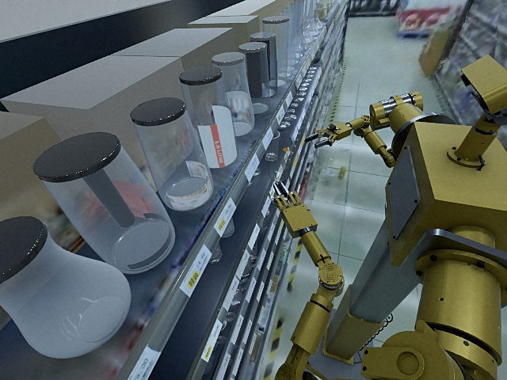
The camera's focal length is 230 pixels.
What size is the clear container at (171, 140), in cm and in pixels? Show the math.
Physical span: about 23.6 cm
Opposite edges: (153, 99), (194, 208)
Span in the image = sqrt((194 - 153)^2 + (208 - 99)^2) = 116 px
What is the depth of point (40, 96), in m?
0.454
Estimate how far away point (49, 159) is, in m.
0.308
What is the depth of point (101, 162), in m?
0.297
